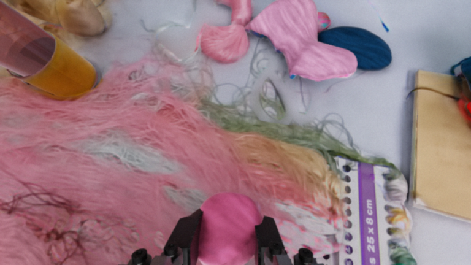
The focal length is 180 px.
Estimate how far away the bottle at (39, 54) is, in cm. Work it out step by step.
True span ≈ 7.9 cm
Edges: (23, 80), (53, 34)
Span in pixels = √((53 − 23)² + (80 − 34)²) = 55 px
Distance from the camera = focal length × true span / span in pixels = 180 × 7.9 / 55 = 25.9 cm
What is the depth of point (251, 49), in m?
0.32
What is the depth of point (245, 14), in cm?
31.9
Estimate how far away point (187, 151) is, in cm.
24.3
